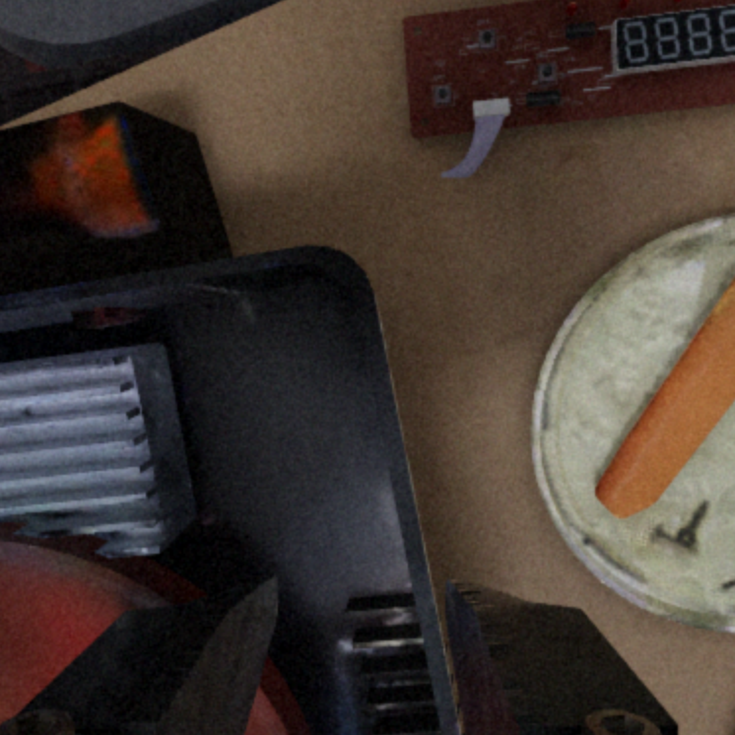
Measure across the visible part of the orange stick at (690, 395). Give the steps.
Real size ≈ 2.3 cm
Edge pixels: (664, 378), (722, 417)
Size in the image = √((722 − 664)² + (417 − 378)²) = 70 px
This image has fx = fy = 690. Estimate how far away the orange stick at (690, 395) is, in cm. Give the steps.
Distance from the camera = focal length × real size / size in the image = 690 × 2.3 / 70 = 22.7 cm
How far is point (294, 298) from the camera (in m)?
0.189
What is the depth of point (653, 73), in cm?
22.9
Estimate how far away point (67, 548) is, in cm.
17.1
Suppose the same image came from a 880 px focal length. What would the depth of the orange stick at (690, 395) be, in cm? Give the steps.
Distance from the camera = focal length × real size / size in the image = 880 × 2.3 / 70 = 28.9 cm
